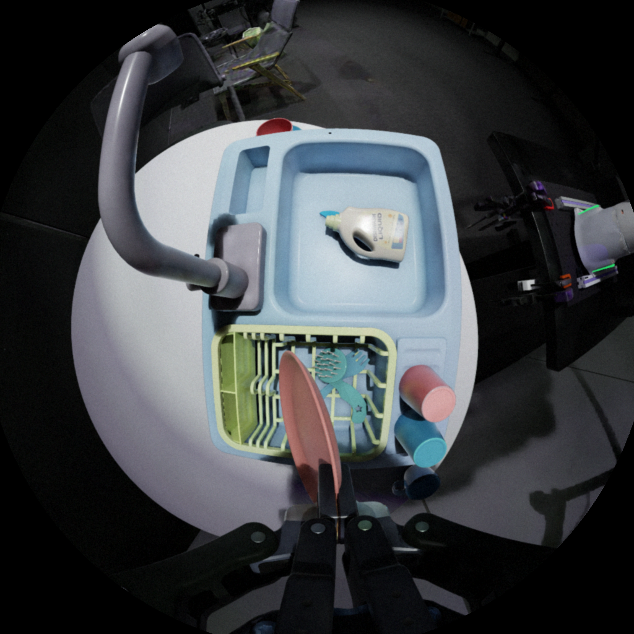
> Distance and direction, both horizontal and vertical, from the gripper's aim to the reddish cup at <424, 399> in cm?
7.1 cm right and 2.0 cm up in the gripper's frame.
> Robot, is the blue cup at <416, 489> under 19 cm from your finger tips?
No
> My camera shows the grey faucet at <241, 244>; should I move up or down in this frame to point straight at it?
The answer is up.
> The yellow dish rack at <228, 410> is to the right of the end effector, true?
No
> Looking down the gripper's axis, how far ahead of the tips is the teal brush at <326, 371> in cm?
Something like 15.8 cm.
> Is my end effector aligned on the teal brush at <326, 371> inside 0.8 cm?
No
